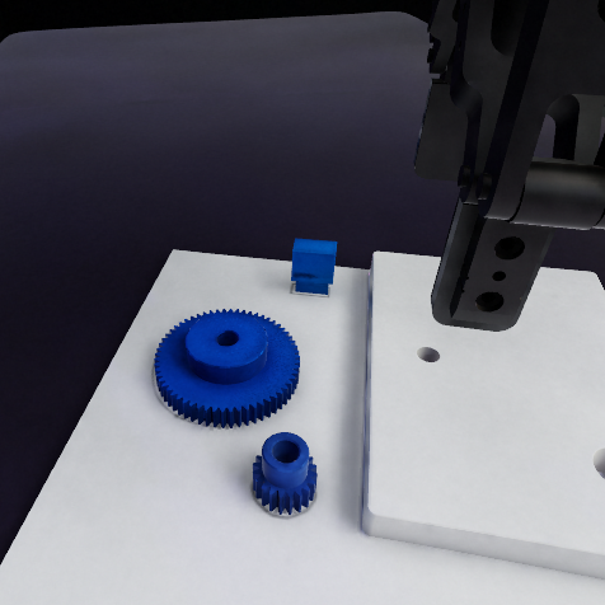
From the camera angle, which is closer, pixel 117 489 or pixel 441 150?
pixel 117 489

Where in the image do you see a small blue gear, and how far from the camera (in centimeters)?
(284, 451), 19.1 centimeters

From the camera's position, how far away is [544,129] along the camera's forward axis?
0.494 metres

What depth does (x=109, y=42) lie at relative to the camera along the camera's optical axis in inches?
27.91

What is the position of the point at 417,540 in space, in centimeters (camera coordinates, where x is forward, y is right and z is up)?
(18.2, 3.5, -7.5)

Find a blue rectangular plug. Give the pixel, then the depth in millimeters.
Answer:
[312,265], 272 millimeters

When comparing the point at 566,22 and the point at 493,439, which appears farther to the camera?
the point at 493,439

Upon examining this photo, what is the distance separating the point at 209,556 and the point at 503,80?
0.511 feet

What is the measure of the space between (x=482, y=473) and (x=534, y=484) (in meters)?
0.016

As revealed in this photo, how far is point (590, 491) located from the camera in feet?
0.622

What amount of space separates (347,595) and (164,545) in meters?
0.059

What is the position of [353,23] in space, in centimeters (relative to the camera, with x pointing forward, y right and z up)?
(80.8, 7.1, 40.6)

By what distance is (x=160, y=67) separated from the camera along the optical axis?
61.9 cm

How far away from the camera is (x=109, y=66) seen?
0.620 meters

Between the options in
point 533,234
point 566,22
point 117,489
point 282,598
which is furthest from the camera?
point 117,489

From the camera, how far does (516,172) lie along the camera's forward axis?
10.5 cm

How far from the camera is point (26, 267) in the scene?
0.984 ft

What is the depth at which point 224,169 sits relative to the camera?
41.1cm

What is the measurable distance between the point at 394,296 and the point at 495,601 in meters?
0.129
